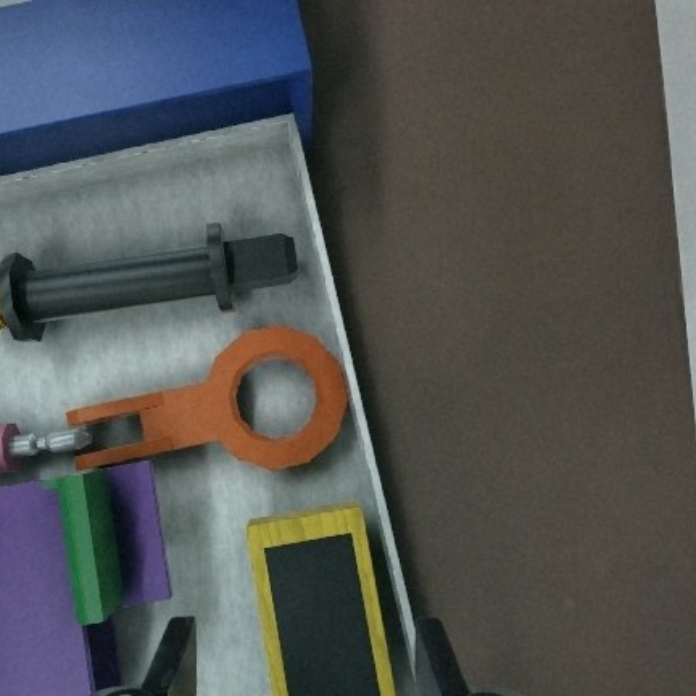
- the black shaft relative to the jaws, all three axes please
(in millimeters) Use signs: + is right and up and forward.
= (-65, 97, 80)
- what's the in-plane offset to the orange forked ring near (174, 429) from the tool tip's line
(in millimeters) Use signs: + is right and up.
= (-47, 41)
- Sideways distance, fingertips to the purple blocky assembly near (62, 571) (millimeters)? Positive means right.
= -81
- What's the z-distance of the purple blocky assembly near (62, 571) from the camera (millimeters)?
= 227
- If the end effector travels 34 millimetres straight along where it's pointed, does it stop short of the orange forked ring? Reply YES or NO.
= YES
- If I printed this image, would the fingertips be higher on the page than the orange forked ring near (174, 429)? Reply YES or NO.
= NO
